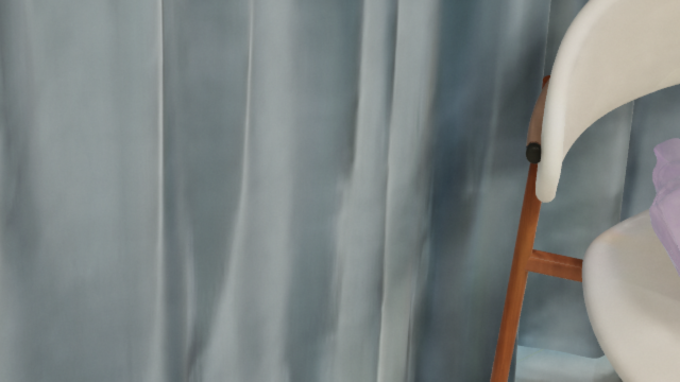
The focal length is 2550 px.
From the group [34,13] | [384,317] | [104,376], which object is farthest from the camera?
[384,317]

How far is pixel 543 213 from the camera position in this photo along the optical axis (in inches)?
145.18

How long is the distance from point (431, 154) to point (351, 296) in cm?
22.3

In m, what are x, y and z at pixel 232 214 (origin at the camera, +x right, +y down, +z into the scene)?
(-0.136, 0.030, 3.205)

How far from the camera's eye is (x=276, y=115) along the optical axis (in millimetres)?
3169

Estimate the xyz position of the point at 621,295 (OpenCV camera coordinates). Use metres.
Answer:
(0.373, 0.139, 3.383)

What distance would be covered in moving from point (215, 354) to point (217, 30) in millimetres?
565

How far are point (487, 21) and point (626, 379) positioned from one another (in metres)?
0.496

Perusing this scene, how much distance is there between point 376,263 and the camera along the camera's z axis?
3.421m

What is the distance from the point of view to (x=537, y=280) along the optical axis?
3779 millimetres

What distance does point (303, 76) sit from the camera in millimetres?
3159

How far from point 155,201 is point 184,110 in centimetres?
11.4

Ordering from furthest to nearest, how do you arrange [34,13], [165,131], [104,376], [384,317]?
[384,317] → [104,376] → [165,131] → [34,13]

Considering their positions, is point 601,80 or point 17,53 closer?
point 17,53

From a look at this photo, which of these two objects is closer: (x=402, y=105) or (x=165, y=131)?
(x=165, y=131)

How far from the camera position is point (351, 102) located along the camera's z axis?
320.3cm

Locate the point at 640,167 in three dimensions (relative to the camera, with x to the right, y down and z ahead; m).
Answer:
(0.447, -0.036, 3.792)

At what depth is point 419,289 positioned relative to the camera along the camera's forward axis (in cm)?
359.0

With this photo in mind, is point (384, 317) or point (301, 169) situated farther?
point (384, 317)

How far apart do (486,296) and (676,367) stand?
0.418 m

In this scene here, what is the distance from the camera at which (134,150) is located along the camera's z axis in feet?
9.850

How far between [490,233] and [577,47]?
413 mm

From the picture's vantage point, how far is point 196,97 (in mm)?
3064
